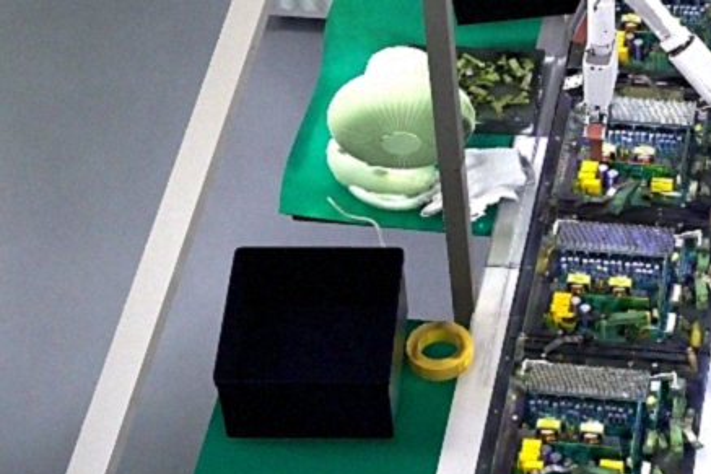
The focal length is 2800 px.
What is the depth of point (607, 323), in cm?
419.7
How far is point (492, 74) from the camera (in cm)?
462.1
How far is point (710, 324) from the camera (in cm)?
423.4
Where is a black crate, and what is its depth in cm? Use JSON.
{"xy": [283, 359], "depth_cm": 422.5}
